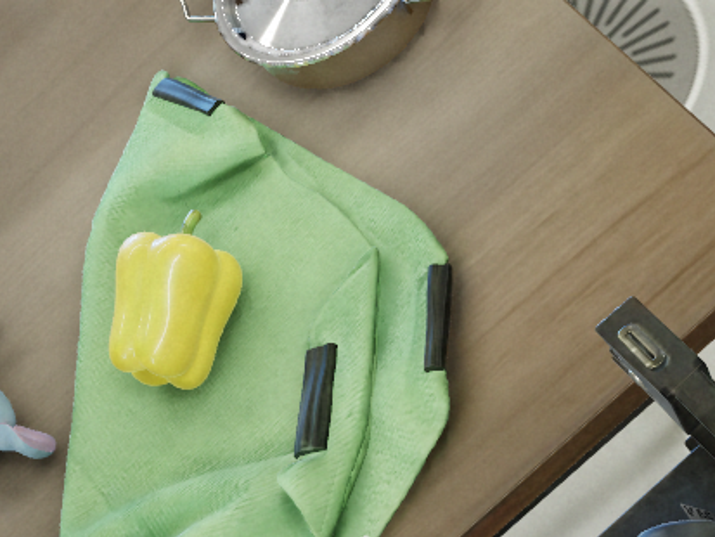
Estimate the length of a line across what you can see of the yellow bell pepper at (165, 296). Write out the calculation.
True span ≈ 4.8 cm
Edge pixels: (116, 292), (235, 303)
Apparent span = √((235 − 116)² + (303 − 292)²) = 120 px
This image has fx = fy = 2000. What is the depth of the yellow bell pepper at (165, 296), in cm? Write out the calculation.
Depth = focal length × true span / apparent span = 2000 × 4.8 / 120 = 80.0 cm
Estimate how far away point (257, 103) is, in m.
0.871
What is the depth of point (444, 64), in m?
0.834
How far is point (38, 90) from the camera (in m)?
0.934
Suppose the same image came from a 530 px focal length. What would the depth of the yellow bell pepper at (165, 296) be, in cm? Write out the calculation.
Depth = focal length × true span / apparent span = 530 × 4.8 / 120 = 21.2 cm
